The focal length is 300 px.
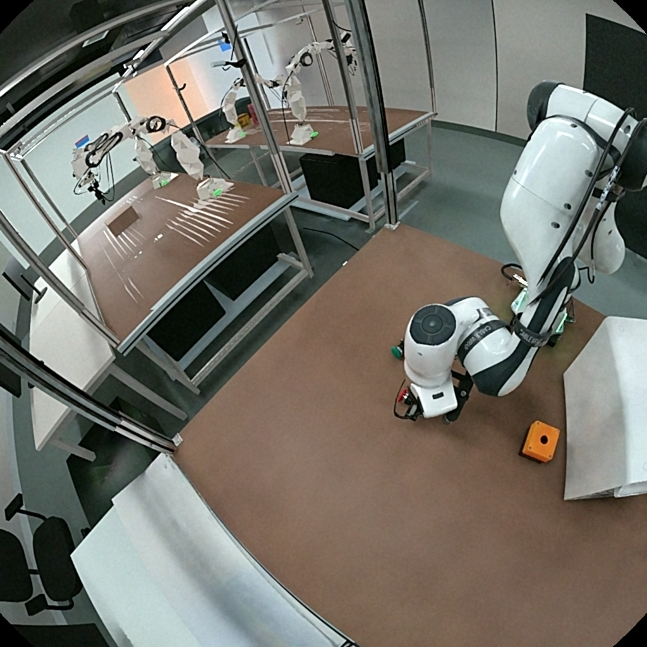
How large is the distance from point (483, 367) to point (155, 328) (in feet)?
5.53

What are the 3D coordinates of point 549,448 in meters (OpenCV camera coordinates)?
(0.524, 0.291, 0.512)

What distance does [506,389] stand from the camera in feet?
1.28

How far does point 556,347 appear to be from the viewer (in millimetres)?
707

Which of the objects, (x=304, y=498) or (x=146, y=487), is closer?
(x=304, y=498)

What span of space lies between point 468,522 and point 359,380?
47.6 cm

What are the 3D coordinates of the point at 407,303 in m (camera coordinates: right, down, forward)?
(0.269, -0.064, 0.928)

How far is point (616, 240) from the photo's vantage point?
1.269 ft

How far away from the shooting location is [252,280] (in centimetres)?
204.7

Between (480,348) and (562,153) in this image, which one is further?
(480,348)

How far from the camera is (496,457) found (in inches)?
23.51

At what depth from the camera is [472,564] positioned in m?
0.46

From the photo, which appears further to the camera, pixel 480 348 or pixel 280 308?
pixel 280 308

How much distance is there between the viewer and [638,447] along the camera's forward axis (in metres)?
0.28

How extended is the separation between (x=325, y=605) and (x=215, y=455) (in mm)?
510

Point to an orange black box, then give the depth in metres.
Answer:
[538, 435], 0.540 metres

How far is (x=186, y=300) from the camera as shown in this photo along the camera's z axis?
1653 millimetres

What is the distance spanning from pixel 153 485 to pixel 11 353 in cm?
60.7
